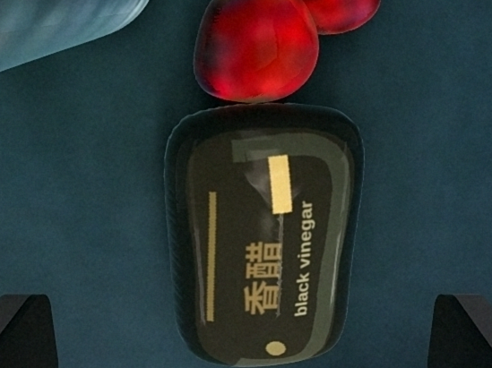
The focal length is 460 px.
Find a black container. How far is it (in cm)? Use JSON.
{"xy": [292, 213], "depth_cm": 11.5}
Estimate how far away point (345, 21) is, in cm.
11.2
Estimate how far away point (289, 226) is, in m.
0.116
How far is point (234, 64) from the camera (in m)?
0.108
